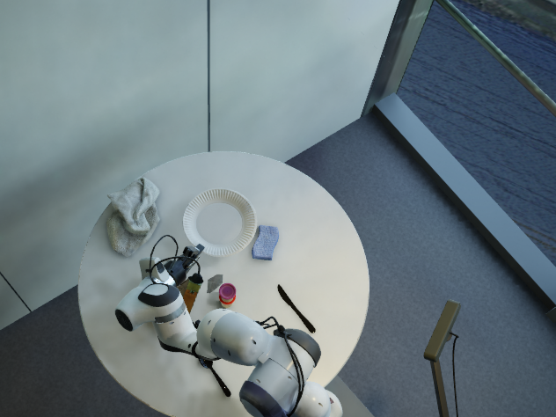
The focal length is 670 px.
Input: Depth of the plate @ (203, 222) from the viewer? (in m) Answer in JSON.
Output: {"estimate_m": 2.03}
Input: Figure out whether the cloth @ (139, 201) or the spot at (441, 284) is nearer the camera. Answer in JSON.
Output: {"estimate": "cloth @ (139, 201)"}
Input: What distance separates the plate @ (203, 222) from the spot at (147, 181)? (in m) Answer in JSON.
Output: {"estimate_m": 0.28}
